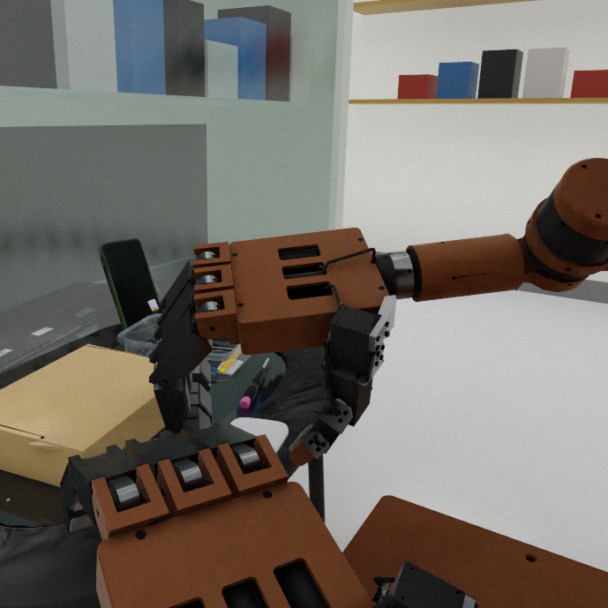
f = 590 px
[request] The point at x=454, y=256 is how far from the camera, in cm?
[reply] approximately 51.2 centimeters
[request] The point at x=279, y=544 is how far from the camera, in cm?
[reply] approximately 31.1 centimeters
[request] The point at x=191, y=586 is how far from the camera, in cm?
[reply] approximately 28.2 centimeters
